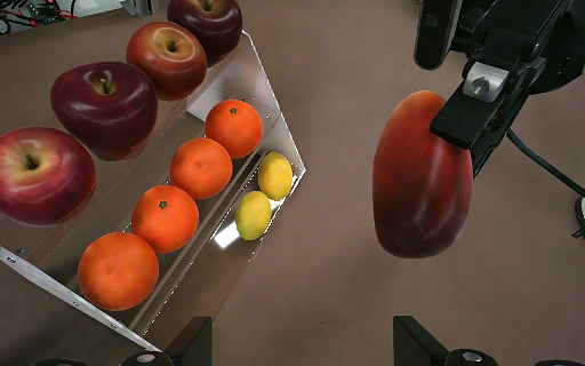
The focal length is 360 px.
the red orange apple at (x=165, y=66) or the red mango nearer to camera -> The red mango.
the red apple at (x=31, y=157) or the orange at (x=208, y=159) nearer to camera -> The red apple.
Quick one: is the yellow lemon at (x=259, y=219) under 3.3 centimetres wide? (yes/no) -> No.
